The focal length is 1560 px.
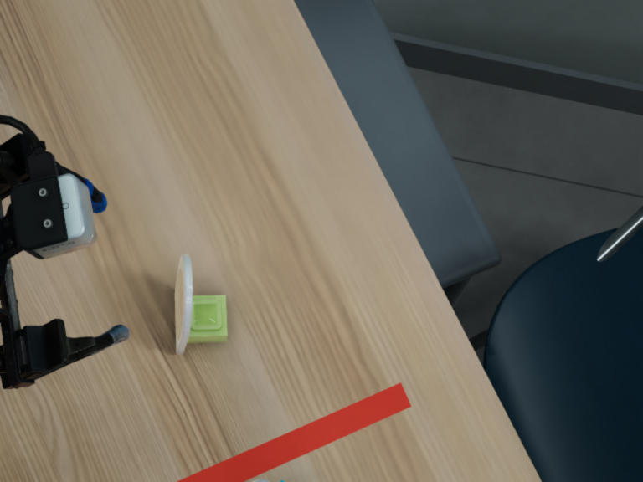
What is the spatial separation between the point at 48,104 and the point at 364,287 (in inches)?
11.37

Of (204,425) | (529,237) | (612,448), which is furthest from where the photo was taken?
(529,237)

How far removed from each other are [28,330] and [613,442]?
0.69 meters

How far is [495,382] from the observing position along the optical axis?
1.48 meters

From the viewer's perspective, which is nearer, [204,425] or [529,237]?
[204,425]

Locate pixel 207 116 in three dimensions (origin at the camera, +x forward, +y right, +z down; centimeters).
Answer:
(124.4, -9.1, -9.9)

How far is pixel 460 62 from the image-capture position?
2066mm

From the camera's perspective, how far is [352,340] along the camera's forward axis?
3.925ft

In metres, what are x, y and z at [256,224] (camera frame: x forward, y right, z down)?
(1.219, -0.051, -0.013)

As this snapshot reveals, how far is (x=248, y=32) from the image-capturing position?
1.27 meters

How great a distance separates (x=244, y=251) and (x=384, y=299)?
115 millimetres

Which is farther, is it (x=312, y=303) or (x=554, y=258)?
(x=554, y=258)

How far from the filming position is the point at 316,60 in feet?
4.16

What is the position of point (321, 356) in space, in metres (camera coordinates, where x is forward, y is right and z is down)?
(1.190, 0.000, 0.088)

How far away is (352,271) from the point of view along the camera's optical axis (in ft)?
3.98

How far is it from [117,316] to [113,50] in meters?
0.22

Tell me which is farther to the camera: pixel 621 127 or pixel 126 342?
pixel 621 127

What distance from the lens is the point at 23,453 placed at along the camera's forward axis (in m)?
1.15

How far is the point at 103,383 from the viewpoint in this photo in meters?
1.17

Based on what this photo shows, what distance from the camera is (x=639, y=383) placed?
1.51m

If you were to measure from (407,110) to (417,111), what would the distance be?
11 mm

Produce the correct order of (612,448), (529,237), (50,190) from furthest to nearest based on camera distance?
(529,237), (612,448), (50,190)

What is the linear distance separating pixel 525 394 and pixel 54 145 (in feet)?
1.72
